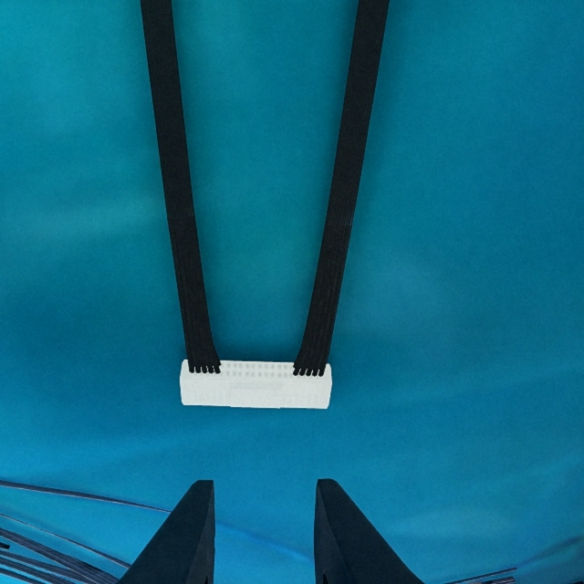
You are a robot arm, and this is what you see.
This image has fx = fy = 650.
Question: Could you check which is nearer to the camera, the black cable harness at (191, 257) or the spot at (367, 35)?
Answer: spot at (367, 35)

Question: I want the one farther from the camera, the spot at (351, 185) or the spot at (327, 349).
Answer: spot at (327, 349)

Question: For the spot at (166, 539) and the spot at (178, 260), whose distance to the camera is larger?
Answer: spot at (178, 260)

